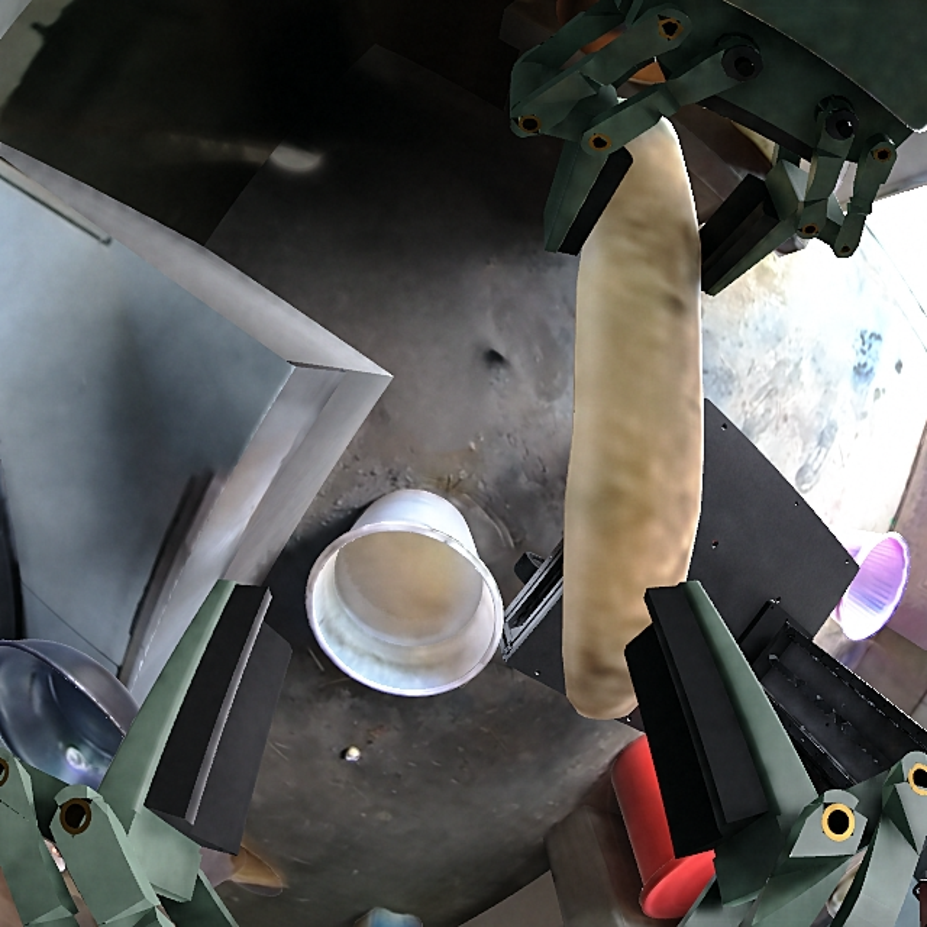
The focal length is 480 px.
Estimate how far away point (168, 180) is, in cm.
66.7
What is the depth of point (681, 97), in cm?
8.6
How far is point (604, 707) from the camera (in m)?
0.139
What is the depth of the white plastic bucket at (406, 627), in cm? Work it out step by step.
Real size ≈ 33.4 cm
Edges: (360, 518), (445, 692)
Size in the image = √((445 - 360)² + (692 - 518)²) = 194 px
Depth = focal length × real size / size in the image = 480 × 33.4 / 194 = 82.6 cm
